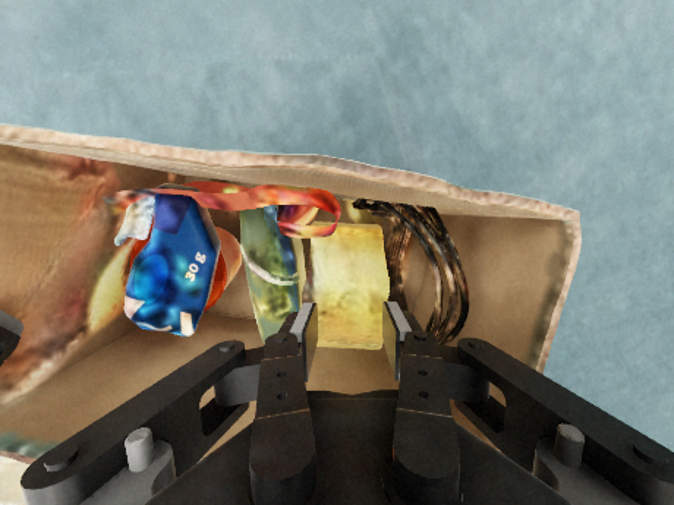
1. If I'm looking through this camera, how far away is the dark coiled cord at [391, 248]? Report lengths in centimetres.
25.1 cm
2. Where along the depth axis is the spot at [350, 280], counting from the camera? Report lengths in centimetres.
17.5 cm
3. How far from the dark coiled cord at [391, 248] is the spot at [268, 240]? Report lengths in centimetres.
11.0 cm
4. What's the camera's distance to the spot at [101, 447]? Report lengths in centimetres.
6.6 cm
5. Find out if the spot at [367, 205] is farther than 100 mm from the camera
yes
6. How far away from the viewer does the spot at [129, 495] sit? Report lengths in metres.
0.063 m
